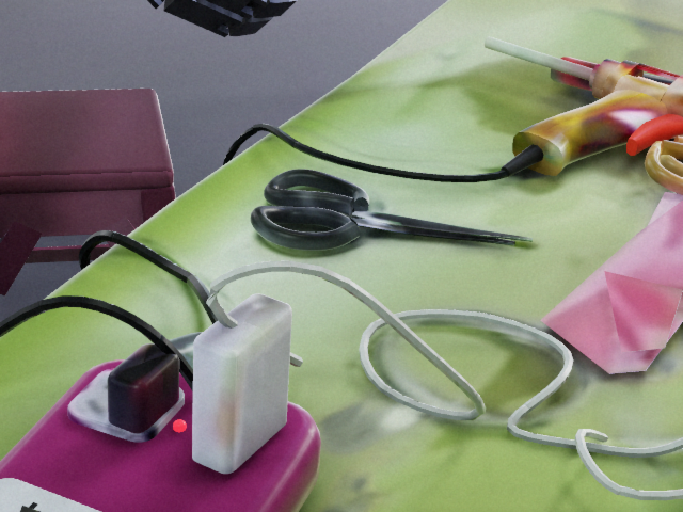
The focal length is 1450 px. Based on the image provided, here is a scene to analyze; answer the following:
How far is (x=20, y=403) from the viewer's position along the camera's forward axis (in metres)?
0.596

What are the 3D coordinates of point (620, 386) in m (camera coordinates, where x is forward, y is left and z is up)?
(0.633, -0.122, -0.057)

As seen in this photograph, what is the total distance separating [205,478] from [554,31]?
0.576m

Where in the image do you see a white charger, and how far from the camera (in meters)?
[241,364], 0.491 meters

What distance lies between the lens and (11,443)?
0.573m

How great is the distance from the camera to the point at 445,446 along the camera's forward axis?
589 mm

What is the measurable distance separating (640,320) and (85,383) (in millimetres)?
248

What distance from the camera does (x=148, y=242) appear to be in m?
0.716

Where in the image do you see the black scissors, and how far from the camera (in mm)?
(297, 204), 737 mm

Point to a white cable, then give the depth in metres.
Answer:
(446, 367), 0.541 metres

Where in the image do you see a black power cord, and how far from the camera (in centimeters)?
(142, 251), 68.3 centimeters

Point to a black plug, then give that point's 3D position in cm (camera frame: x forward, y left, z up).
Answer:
(134, 402), at (51.6, 7.4, -5.2)

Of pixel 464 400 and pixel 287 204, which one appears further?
pixel 287 204

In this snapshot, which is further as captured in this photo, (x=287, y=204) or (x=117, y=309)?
(x=287, y=204)

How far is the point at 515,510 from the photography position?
0.557 meters

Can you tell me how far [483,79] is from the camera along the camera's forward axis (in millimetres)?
920

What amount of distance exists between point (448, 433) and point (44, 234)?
1155mm

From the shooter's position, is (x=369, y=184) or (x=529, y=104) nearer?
(x=369, y=184)

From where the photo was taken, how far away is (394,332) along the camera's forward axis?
0.660 meters

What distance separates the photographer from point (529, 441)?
59.3cm

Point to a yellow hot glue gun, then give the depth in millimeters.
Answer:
(661, 116), 825 millimeters

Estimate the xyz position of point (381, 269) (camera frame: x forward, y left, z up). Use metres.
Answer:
(0.708, -0.020, -0.007)

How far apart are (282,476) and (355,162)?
0.290 m
